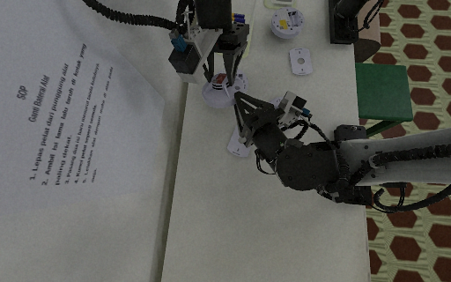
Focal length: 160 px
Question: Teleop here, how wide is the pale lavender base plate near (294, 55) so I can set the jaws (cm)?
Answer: Somewhere near 6.2 centimeters.

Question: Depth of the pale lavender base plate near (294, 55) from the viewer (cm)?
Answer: That's 48.1 centimeters.

